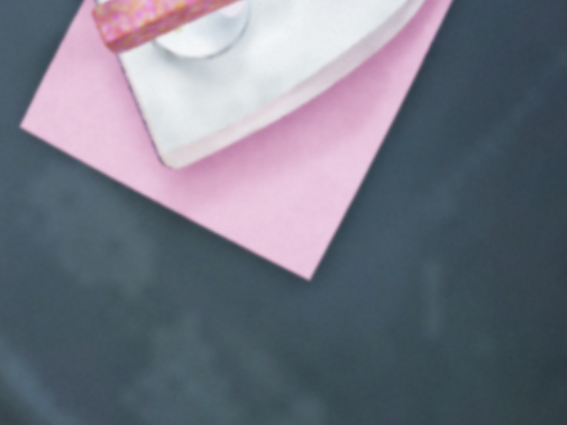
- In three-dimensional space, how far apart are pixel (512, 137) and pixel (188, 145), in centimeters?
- Straight line: 12.1 centimeters.
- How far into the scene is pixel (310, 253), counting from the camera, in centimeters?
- 22.1 centimeters, roughly.
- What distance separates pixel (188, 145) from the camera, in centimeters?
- The depth is 19.3 centimeters.
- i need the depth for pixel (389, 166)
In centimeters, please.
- About 22.2 centimeters.
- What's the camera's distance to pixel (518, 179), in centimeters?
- Looks like 22.4 centimeters.
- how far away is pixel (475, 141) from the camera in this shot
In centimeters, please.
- 22.2 centimeters from the camera.
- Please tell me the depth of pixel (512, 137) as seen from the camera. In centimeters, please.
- I'd say 22.3 centimeters.
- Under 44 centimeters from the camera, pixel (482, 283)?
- Yes.
